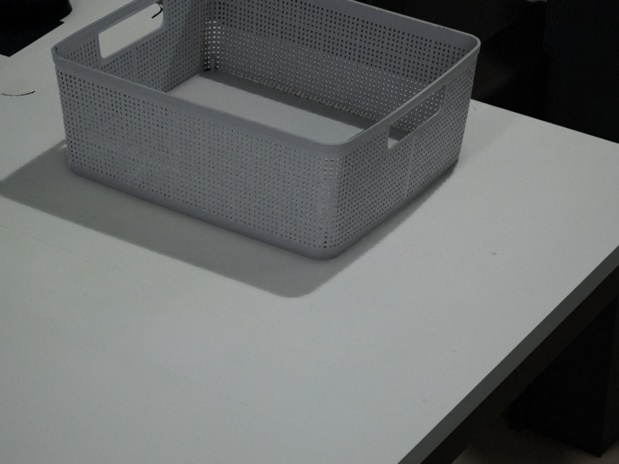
The grey container at (141,144) is how far from the camera, in feet? Leave out the unit.
Answer: 7.5
If I'm looking through this camera, how far away is the spot at (559,272), in feet? Leave out the unit.
Answer: 7.3
distance camera the spot at (419,36)
Report lengths in feet. Leave out the unit.
Answer: 7.9
